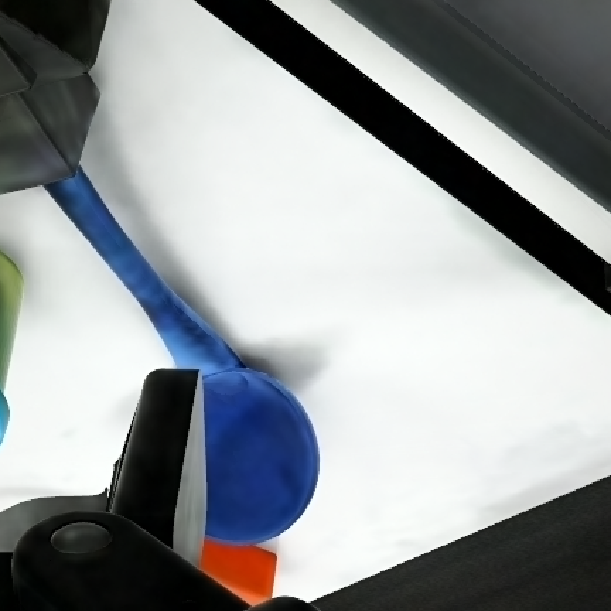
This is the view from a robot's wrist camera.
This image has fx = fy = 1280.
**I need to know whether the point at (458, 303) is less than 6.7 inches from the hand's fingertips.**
No.

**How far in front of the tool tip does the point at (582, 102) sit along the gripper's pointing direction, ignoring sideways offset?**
About 10.9 inches.

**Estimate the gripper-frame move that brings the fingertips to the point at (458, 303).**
Right 1.4 inches, down 4.8 inches, forward 13.7 inches.

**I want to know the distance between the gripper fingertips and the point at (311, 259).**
About 14.2 inches.

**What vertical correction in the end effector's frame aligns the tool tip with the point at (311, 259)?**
Down 4.0 inches.

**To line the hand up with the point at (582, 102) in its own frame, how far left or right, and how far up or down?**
Right 2.5 inches, down 0.8 inches.

